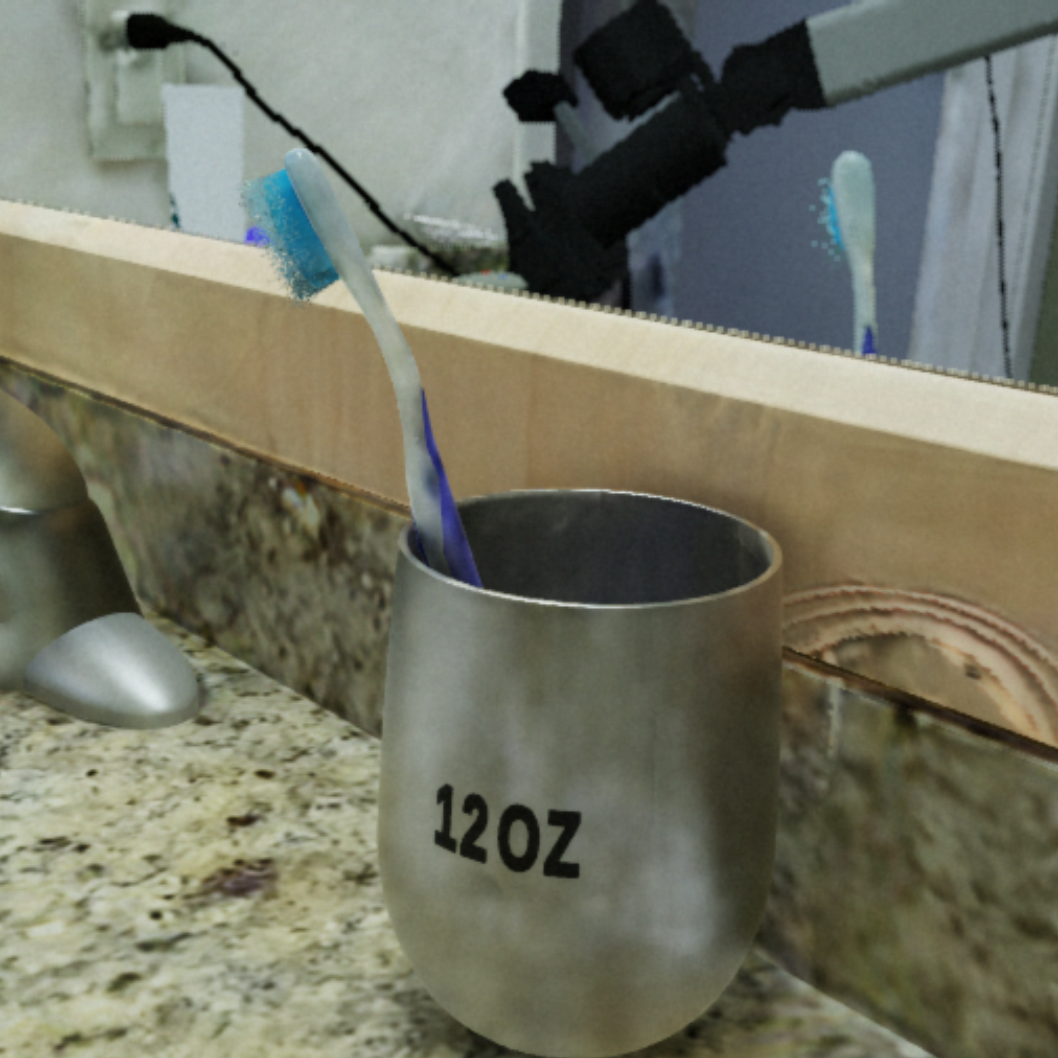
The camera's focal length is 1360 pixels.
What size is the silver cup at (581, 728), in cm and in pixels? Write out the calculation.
Physical span ≈ 12.5 cm
Opposite edges: (565, 1057), (593, 489)
Span in the image = √((593 - 565)² + (1057 - 489)²) = 569 px
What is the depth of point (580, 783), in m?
0.252
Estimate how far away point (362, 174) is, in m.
0.405
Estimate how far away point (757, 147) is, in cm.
30.1
